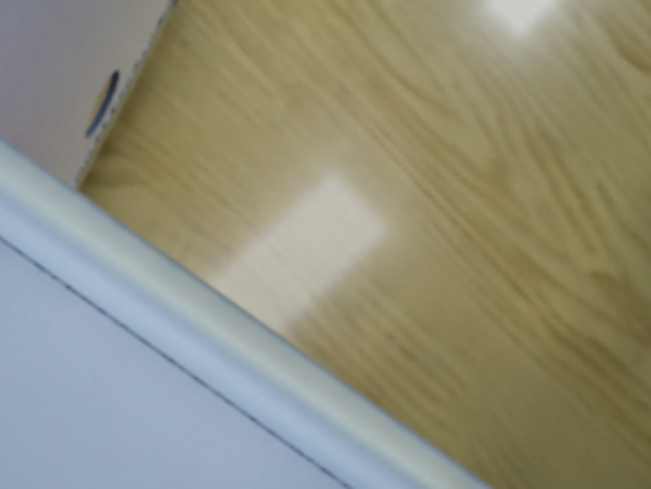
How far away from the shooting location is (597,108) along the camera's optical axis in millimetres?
512

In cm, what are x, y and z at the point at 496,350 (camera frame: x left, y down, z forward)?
(-8.4, 5.1, 46.5)

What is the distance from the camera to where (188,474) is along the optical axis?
14.7 cm

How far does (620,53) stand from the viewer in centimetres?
52.4

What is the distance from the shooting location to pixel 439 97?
19.46 inches

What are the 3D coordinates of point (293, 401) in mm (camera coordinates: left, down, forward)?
(5, 25, 152)

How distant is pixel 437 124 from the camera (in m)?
0.49

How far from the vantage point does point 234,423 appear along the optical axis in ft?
0.49

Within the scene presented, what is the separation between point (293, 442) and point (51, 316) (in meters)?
0.04

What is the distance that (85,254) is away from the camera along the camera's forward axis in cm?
15.2

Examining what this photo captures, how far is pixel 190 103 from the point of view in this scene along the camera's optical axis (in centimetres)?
46.6

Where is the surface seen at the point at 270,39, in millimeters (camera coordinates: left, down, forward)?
(29, -107, 484)

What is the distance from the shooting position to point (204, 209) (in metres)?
0.45
